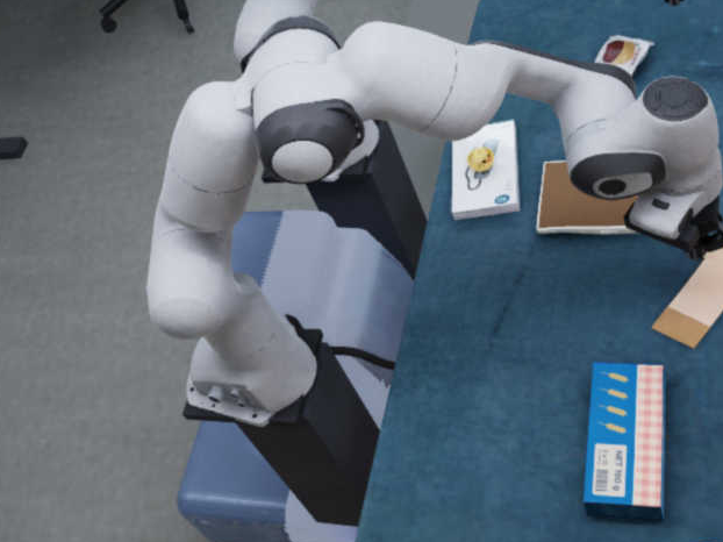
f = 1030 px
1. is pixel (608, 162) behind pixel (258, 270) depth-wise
no
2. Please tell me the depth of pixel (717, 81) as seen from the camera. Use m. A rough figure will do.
about 1.8 m
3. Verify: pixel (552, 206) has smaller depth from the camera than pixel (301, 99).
no
